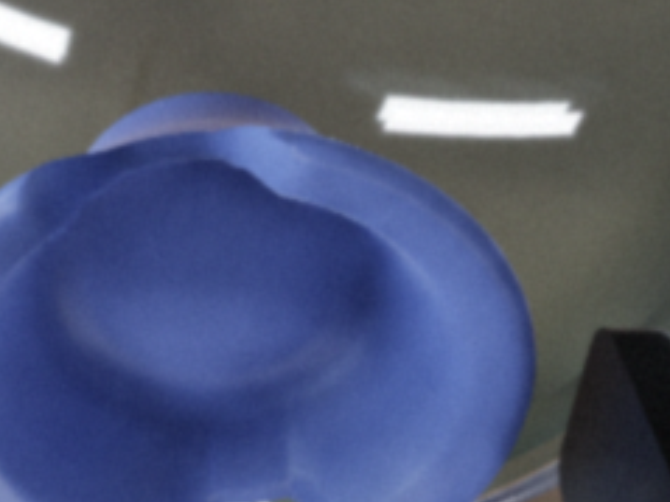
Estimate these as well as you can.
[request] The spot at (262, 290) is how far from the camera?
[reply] 13.0 cm.
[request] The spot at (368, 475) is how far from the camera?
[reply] 12.9 cm.
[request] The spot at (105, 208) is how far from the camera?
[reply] 12.1 cm.
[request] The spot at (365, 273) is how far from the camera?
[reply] 12.9 cm.
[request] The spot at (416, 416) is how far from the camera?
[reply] 12.5 cm.
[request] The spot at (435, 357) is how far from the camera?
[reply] 12.1 cm.
